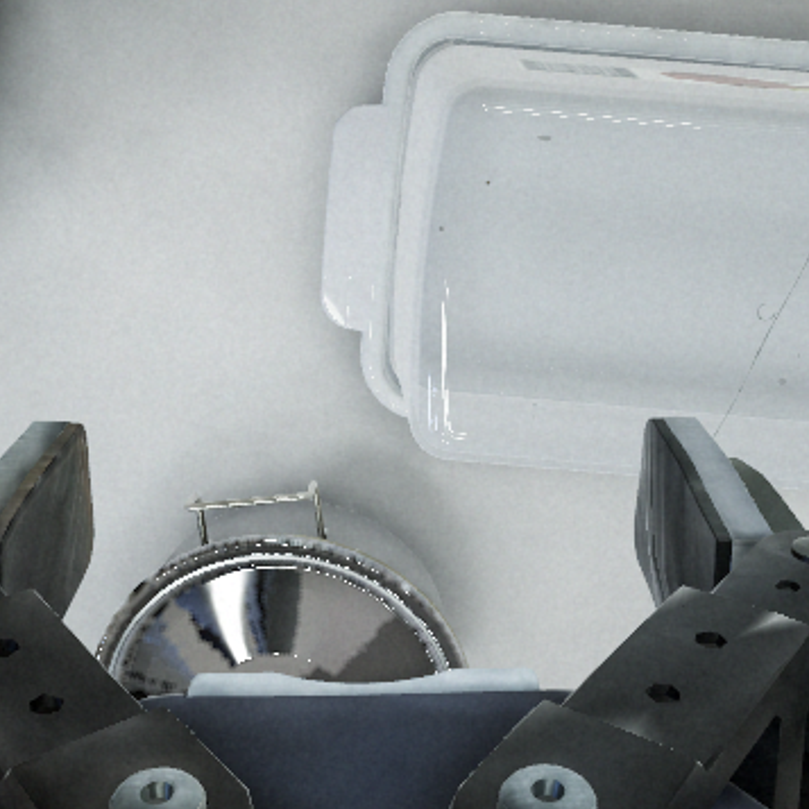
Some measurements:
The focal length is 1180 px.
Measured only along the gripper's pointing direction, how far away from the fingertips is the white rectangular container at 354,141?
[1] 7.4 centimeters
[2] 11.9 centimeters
2
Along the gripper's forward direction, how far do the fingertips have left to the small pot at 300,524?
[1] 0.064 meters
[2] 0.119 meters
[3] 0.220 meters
2
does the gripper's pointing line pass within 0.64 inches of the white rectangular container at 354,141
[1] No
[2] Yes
1
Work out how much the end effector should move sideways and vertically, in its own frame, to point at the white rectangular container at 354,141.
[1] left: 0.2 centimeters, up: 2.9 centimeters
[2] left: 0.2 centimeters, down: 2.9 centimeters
1
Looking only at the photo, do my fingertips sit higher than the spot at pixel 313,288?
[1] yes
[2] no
2
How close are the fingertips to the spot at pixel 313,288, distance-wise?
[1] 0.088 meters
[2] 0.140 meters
2
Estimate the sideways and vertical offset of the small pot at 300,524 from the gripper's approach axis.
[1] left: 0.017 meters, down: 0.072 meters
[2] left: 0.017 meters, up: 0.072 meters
1
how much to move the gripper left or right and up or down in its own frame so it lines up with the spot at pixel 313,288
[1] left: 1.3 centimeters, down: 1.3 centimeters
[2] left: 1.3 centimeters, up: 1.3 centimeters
1
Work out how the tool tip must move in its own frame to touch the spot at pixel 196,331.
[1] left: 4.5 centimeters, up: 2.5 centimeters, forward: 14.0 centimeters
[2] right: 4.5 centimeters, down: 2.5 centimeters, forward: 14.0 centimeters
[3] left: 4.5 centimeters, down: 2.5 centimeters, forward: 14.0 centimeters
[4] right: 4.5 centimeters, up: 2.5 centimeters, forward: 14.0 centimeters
3
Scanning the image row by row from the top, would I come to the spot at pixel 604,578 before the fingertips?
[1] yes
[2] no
2
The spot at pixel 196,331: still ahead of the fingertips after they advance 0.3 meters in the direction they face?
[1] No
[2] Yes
1
